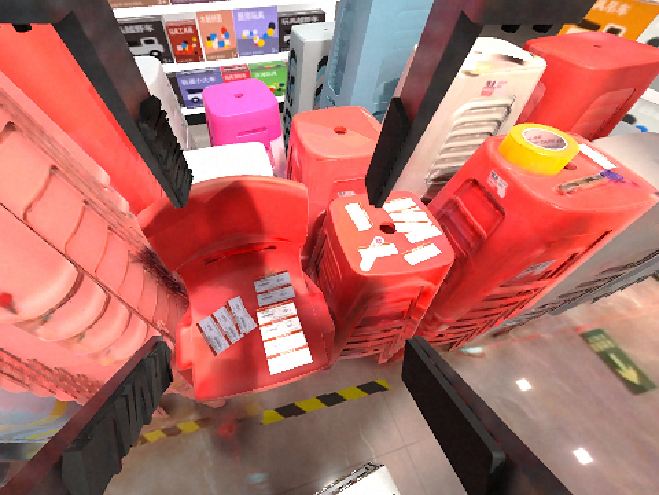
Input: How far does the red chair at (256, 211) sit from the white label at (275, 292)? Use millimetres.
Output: Around 222 mm
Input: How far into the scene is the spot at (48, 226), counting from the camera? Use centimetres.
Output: Around 31.6 cm
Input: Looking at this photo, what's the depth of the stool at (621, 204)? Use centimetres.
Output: Around 63.8 cm
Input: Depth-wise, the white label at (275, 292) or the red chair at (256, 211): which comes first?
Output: The red chair
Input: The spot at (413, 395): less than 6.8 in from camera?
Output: Yep
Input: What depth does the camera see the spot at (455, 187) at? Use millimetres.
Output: Around 828 mm
